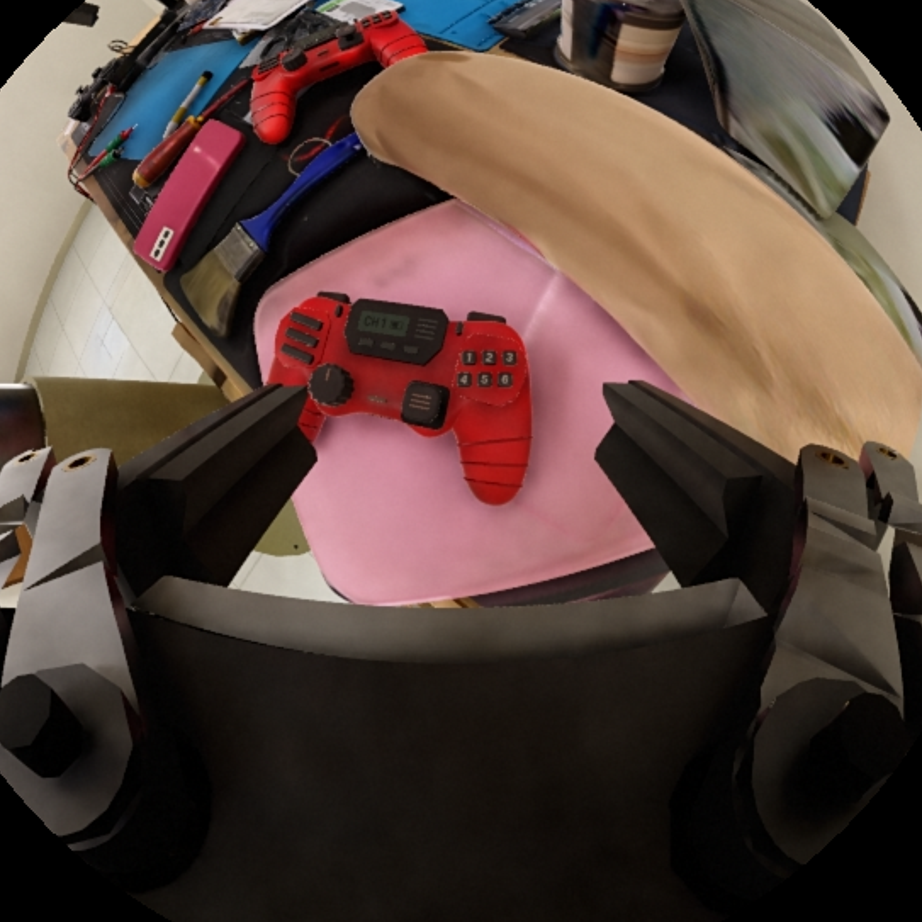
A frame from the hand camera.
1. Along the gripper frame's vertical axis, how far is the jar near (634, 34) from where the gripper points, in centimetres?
For the arm to point straight at the jar near (634, 34), its up/down shift in the tool frame is 24.2 centimetres up.
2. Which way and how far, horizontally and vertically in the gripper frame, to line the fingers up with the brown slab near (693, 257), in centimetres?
To line the gripper up with the brown slab near (693, 257) in its own frame, it should move 12.5 centimetres to the right and 6.1 centimetres up.
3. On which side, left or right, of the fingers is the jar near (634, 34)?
The jar near (634, 34) is positioned to the gripper's right.
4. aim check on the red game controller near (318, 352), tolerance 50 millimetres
No.
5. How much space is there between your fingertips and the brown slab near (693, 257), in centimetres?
Measured at the fingertips, my distance to the brown slab near (693, 257) is 16.1 centimetres.
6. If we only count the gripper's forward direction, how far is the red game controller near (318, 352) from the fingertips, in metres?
The remaining forward travel before the fingers are even with the red game controller near (318, 352) is 0.091 metres.
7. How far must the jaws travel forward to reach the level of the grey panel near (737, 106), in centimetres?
In the gripper's forward direction, the gap from the tips to the grey panel near (737, 106) measures 13.0 centimetres.
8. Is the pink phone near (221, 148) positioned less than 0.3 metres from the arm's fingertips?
No.
